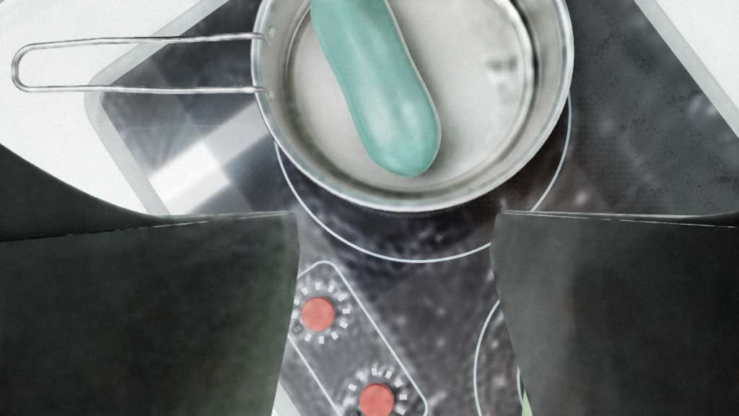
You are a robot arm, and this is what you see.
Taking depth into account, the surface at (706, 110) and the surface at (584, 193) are 2 inches apart.
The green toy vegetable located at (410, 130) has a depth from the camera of 7 inches.
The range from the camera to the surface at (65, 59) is 9 inches.
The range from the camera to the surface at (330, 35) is 7 inches.
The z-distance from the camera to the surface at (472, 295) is 8 inches.
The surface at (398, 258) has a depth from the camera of 8 inches.
